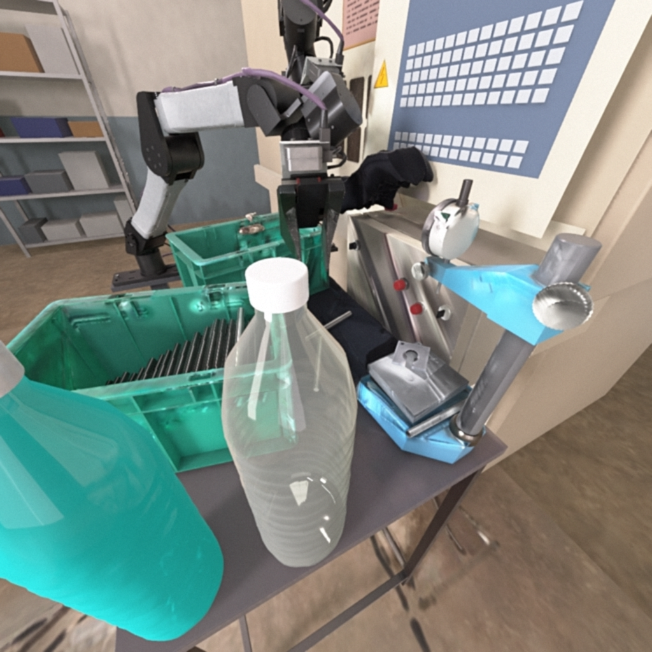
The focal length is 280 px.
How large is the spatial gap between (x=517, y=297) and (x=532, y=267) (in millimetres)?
37

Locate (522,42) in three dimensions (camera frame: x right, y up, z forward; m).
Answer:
(0.234, 0.337, 0.338)

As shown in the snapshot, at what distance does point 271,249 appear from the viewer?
0.594 meters

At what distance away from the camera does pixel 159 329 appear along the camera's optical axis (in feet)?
1.456

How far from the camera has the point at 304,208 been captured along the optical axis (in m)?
0.414

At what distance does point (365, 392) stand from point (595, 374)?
1144 millimetres

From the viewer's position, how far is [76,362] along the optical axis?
40.2 centimetres

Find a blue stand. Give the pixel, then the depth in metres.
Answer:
(542,307), 0.208 metres

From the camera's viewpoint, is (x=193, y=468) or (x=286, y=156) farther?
(x=193, y=468)

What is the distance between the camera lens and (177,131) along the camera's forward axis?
49.1cm

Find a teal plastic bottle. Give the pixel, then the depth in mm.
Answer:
(64, 481), 122 mm

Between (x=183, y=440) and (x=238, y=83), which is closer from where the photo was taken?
(x=183, y=440)

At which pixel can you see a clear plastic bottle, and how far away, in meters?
(279, 385), 0.145 meters

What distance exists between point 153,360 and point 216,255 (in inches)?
13.82

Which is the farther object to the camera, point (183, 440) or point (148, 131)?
point (148, 131)

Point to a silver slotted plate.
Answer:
[402,360]

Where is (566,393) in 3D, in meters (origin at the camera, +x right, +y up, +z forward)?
(0.863, -0.243, 1.018)

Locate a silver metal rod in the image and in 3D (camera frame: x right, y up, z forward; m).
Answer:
(414, 429), at (0.109, -0.128, 0.351)

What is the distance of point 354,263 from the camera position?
651mm

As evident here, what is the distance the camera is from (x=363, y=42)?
2.472ft

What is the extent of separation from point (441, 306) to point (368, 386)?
0.165m

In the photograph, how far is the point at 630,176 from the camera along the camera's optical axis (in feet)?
1.288
